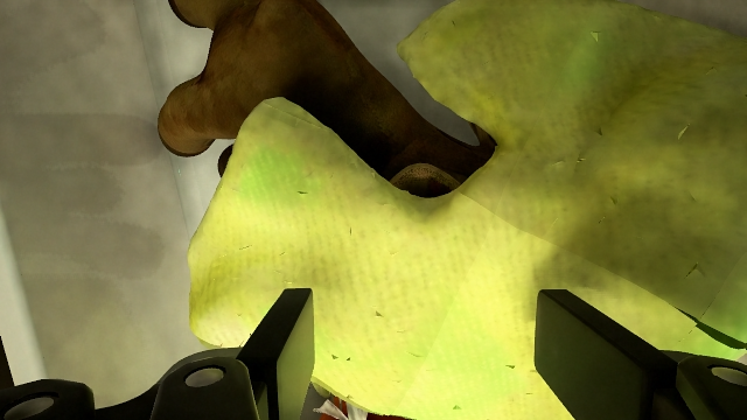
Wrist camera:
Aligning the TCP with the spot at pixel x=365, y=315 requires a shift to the left.
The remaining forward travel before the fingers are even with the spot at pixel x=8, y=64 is 0.045 metres.
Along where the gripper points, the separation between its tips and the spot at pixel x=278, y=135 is 0.015 metres.
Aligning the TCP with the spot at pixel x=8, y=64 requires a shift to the left.
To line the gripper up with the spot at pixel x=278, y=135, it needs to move 0.041 metres left.
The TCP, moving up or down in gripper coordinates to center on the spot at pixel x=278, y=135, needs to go 0.050 metres up.
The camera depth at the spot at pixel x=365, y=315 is 0.113 metres.
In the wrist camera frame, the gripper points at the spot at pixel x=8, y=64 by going up.
